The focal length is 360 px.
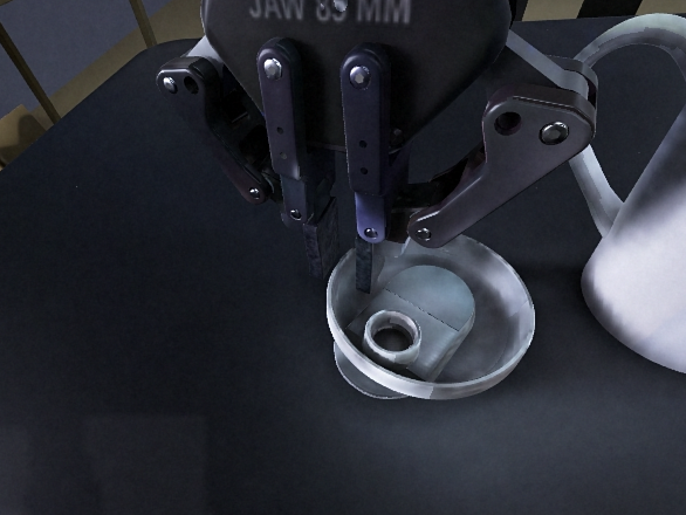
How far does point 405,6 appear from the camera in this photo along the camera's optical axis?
8.4cm

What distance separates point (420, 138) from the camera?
0.284 meters

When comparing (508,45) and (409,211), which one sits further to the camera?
(409,211)

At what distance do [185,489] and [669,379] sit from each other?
195 mm

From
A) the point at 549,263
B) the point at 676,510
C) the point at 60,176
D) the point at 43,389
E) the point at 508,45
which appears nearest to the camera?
the point at 508,45

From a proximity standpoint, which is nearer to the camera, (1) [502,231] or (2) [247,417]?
(2) [247,417]

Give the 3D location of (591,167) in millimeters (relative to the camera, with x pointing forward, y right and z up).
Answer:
(171, 105, 38)

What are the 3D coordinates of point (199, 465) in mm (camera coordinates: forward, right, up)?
(132, -56, -81)

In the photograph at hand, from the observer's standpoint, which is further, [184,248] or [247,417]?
[184,248]

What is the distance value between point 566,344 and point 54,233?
0.299m

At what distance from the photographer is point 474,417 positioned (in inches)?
5.78

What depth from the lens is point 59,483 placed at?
0.412ft

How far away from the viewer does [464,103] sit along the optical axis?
1.041 feet

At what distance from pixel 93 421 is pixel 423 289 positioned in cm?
15.9

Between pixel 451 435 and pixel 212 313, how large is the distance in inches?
4.81

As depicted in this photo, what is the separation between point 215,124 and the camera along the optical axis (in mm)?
130

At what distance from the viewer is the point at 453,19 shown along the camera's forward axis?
3.26 inches

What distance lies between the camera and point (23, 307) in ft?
0.596

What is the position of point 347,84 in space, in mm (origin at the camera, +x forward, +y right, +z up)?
(95, 0, 44)

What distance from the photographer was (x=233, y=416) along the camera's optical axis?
0.145m

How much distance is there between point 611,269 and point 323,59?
147mm

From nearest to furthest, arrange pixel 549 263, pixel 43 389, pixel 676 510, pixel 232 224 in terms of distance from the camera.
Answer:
pixel 676 510 → pixel 43 389 → pixel 549 263 → pixel 232 224

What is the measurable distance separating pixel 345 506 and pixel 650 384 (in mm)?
130
